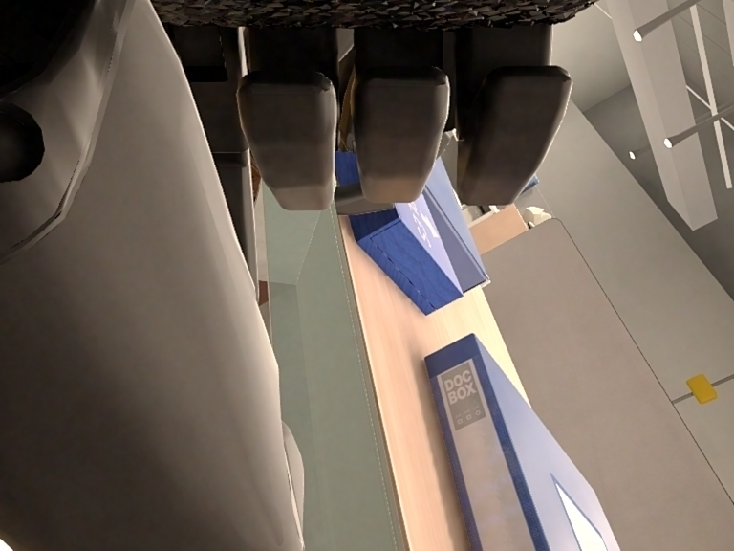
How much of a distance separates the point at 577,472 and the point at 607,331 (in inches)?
40.37

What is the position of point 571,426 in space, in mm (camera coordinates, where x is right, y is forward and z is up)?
(442, 1351, -326)

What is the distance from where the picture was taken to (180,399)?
51mm

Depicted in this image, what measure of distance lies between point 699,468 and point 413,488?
1.122m

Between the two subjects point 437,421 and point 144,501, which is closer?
point 144,501

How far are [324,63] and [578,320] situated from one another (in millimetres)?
1467

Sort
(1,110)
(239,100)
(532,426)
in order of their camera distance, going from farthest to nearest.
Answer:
(532,426) → (239,100) → (1,110)

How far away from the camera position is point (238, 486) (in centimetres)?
6.1

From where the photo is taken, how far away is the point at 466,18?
10.3cm

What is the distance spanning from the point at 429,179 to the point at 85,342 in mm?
562

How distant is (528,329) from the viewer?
1546mm

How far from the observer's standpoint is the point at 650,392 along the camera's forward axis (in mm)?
1303

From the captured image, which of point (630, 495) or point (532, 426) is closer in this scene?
point (532, 426)

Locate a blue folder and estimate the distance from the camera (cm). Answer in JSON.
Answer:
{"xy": [504, 458], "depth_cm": 31.5}

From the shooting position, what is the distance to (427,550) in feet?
0.829

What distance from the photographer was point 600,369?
4.555ft

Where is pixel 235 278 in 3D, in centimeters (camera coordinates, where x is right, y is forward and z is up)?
(-1.4, 6.6, 0.0)

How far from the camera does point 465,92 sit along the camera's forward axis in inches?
4.55
